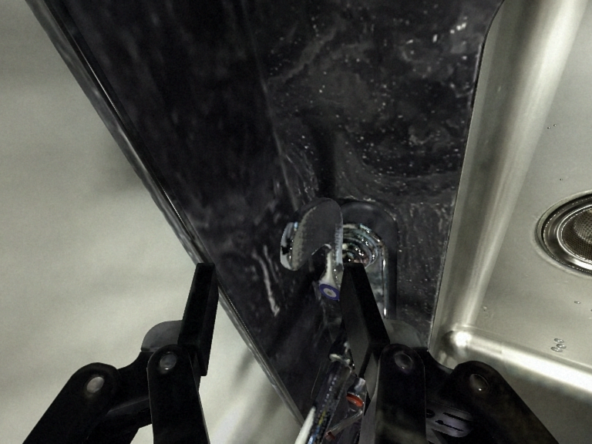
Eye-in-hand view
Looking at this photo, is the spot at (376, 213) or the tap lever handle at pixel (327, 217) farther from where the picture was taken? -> The spot at (376, 213).
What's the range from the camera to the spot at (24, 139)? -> Roughly 110 mm.
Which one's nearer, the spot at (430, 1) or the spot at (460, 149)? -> The spot at (430, 1).
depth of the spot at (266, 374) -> Roughly 318 mm.
